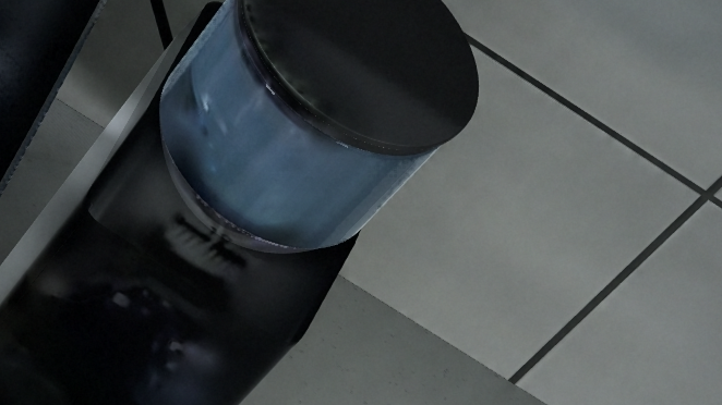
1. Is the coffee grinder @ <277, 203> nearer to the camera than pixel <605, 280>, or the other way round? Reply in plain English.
Out of pixel <605, 280> and the coffee grinder @ <277, 203>, closest to the camera is the coffee grinder @ <277, 203>.
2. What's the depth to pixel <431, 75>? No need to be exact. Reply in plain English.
Pixel <431, 75> has a depth from the camera of 115 centimetres.
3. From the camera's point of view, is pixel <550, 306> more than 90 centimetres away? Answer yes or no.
Yes.
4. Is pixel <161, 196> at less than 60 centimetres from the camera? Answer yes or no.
No.
